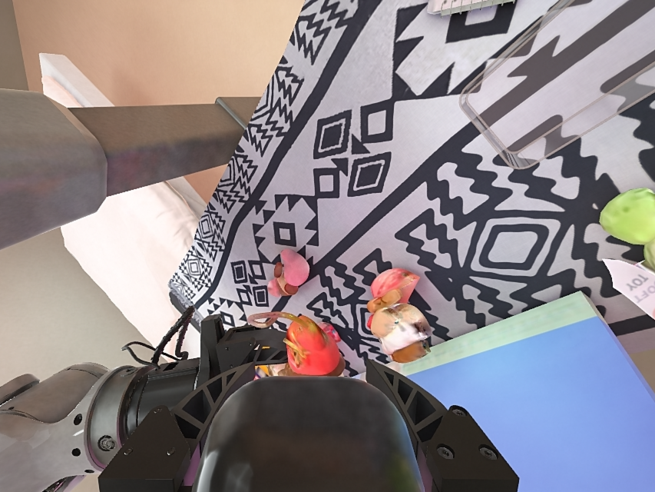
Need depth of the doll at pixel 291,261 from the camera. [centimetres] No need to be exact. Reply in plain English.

I'd say 50 centimetres.

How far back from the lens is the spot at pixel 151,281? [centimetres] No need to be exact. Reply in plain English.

About 139 centimetres from the camera.

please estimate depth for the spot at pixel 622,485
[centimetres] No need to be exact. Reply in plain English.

About 23 centimetres from the camera.

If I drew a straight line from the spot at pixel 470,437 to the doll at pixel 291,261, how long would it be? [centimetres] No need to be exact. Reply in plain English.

Around 42 centimetres.

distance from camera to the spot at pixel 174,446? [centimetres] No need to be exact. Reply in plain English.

Roughly 9 centimetres from the viewpoint.

